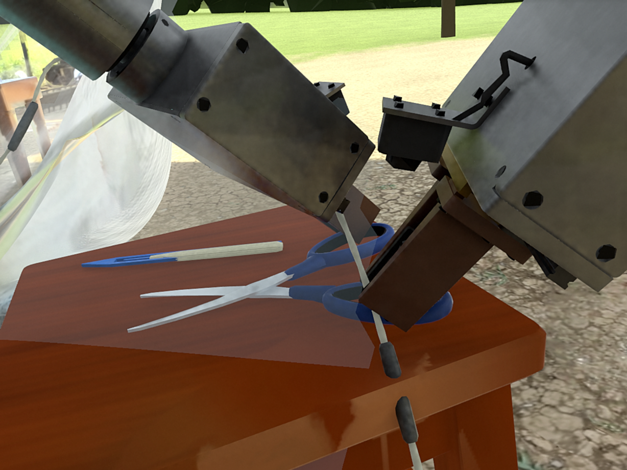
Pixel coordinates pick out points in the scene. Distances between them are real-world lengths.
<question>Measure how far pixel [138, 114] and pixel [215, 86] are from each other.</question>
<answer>Around 0.113m, point to point.</answer>
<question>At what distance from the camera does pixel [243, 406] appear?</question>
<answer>0.213m.</answer>
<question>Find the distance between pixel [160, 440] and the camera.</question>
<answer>It's 0.200m away.</answer>
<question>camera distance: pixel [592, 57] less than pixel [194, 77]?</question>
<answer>yep</answer>
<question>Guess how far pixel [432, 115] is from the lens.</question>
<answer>0.194m, roughly.</answer>
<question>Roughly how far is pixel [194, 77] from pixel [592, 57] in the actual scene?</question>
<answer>Just about 0.138m.</answer>
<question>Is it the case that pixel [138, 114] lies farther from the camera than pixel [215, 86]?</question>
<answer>yep</answer>
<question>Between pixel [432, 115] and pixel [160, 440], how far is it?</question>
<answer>It comes to 0.163m.</answer>
